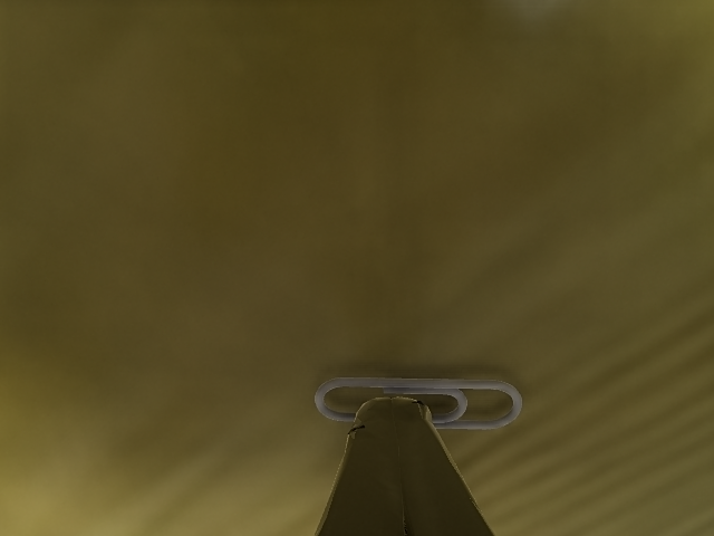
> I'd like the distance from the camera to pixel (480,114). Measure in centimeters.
8.5
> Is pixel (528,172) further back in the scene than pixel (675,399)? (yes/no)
no
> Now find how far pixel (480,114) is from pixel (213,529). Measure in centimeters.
8.1
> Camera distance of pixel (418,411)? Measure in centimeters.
9.3
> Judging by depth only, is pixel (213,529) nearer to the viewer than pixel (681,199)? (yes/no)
no
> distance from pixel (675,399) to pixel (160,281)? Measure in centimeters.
7.2
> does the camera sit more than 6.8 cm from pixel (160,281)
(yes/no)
yes
